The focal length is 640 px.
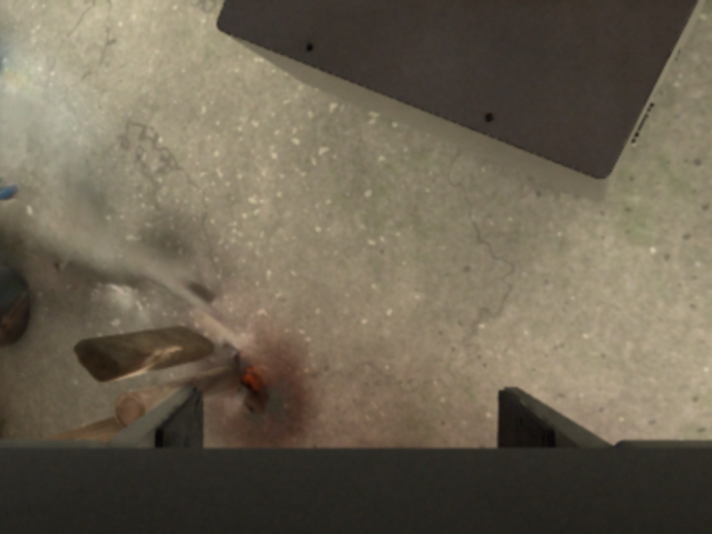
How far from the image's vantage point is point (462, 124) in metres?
0.739

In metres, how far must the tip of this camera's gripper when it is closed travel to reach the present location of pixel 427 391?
0.917

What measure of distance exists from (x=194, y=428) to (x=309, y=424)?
1016 mm

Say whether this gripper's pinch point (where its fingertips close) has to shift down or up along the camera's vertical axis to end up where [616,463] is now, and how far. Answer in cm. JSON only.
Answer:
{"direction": "up", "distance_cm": 2.0}

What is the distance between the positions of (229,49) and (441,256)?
57.6 centimetres

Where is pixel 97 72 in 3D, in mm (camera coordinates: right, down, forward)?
(-548, -412, 1332)

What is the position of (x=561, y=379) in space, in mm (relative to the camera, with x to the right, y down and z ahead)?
(322, 177, 1011)

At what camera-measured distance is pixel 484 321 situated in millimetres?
1052

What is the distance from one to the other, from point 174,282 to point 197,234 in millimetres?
111

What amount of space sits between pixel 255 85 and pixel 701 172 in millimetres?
766

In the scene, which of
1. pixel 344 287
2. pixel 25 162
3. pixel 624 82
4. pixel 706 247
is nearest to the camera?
pixel 624 82

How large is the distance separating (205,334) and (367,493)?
1198 mm

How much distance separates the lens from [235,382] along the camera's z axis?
1189mm

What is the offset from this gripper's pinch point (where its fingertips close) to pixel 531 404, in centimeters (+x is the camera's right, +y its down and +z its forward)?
(4.8, -1.2, -2.1)

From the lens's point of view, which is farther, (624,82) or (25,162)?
(25,162)

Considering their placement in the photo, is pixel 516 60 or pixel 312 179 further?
pixel 312 179

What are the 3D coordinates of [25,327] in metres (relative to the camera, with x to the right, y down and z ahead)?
(-0.738, 0.136, 1.397)

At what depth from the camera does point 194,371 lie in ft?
4.093

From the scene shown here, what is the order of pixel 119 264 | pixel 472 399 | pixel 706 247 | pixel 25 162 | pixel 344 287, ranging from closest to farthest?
pixel 706 247, pixel 472 399, pixel 344 287, pixel 119 264, pixel 25 162

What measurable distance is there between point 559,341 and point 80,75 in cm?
110.5

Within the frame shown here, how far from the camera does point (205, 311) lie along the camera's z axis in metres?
1.238

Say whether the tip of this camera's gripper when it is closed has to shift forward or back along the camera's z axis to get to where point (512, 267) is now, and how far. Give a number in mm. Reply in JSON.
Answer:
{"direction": "forward", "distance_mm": 846}

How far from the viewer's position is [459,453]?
0.099 metres

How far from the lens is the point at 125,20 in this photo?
130.6cm

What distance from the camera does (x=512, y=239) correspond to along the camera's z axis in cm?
103.6

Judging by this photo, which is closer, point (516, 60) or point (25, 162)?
point (516, 60)

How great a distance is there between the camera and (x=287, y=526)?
72mm
